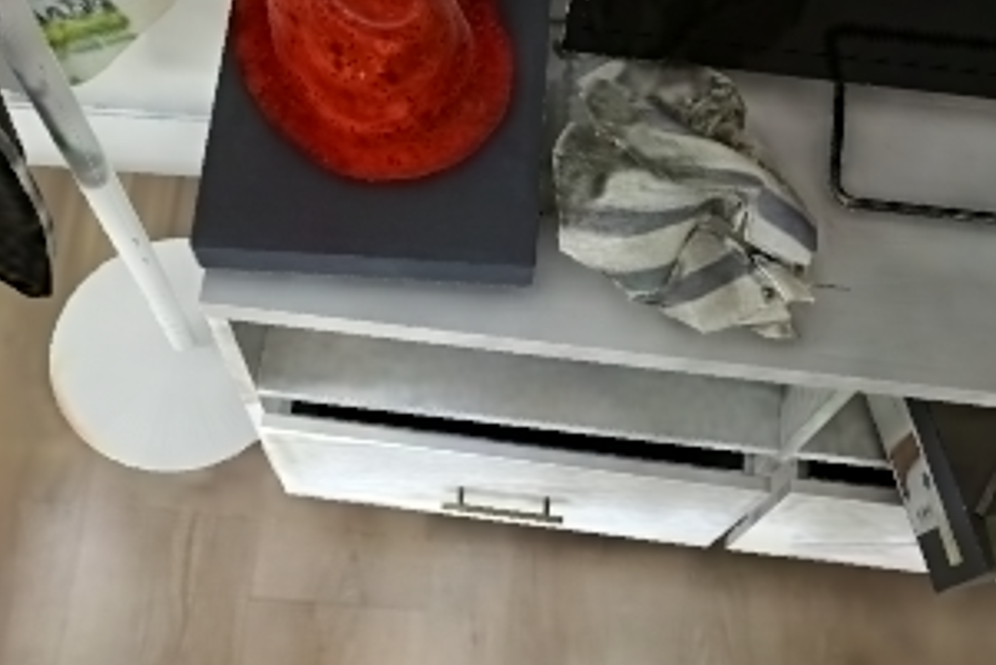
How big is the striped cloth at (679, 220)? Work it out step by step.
True size ≈ 24.7 cm
Edge pixels: (589, 73), (742, 323)
Size in the image = √((742 - 589)² + (323 - 73)²) = 293 px
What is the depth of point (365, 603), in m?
1.45
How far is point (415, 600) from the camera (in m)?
1.46
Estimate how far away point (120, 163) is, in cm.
163.1
